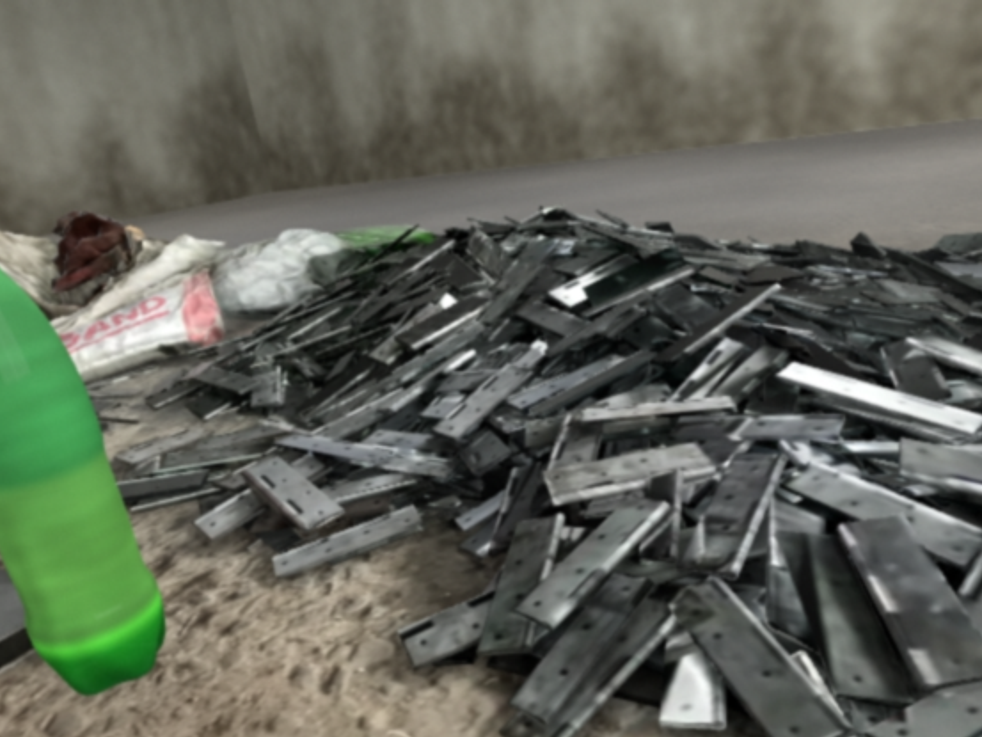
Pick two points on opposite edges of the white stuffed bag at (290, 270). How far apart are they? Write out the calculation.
Actual size: about 25.6 cm
Edge pixels: (209, 295), (354, 252)
Size in pixels = sqrt((354 - 209)^2 + (295 - 252)^2) = 151 px
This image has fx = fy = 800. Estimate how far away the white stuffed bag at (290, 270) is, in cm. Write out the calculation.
Distance from the camera = focal length * actual size / size in pixels = 800 * 25.6 / 151 = 135.6 cm
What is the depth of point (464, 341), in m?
0.93
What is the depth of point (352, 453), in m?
0.75
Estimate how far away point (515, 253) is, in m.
1.11
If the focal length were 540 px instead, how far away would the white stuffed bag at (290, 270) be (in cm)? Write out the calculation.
Distance from the camera = focal length * actual size / size in pixels = 540 * 25.6 / 151 = 91.5 cm
